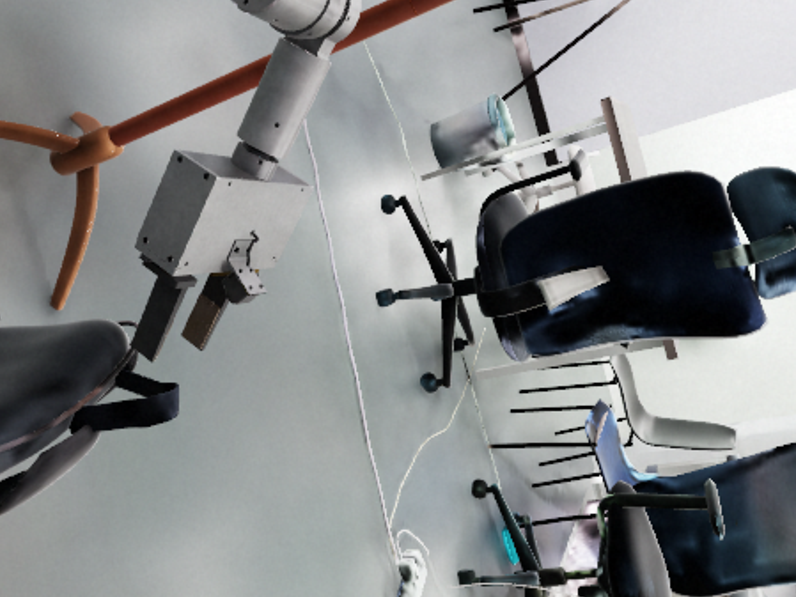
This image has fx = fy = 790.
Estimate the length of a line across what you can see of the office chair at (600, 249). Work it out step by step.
Actual size ≈ 60.8 cm
Opposite edges: (583, 150), (618, 343)
Apparent size = sqrt((618 - 583)^2 + (343 - 150)^2) = 196 px
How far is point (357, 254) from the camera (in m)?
2.429
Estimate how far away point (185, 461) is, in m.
1.535
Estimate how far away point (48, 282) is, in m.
1.335
